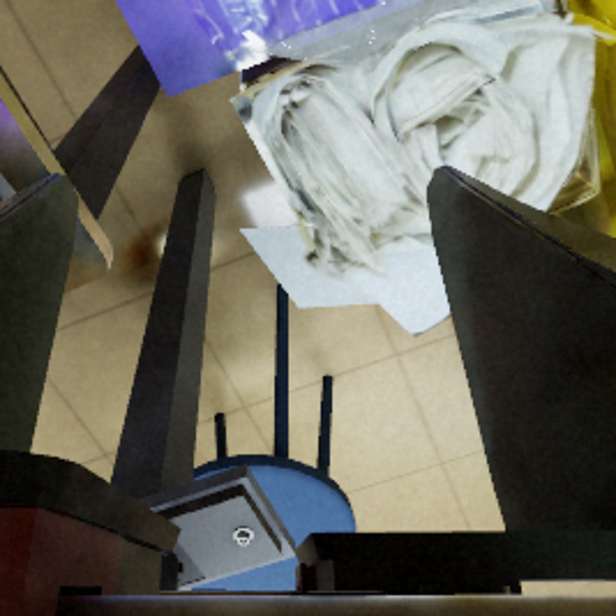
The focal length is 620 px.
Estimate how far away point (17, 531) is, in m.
0.029
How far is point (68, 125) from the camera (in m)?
1.116
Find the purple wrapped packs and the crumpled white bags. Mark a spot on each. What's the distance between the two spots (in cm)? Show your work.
Purple wrapped packs: at (174, 3), depth ≈ 62.6 cm
Crumpled white bags: at (504, 81), depth ≈ 61.2 cm
Difference across the image ≈ 34.0 cm
Depth difference = 62.6 - 61.2 = 1.4 cm
Straight-line distance = √(difference across the image² + depth difference²) = √(34.0² + 1.4²) = 34.0 cm
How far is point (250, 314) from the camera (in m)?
1.308
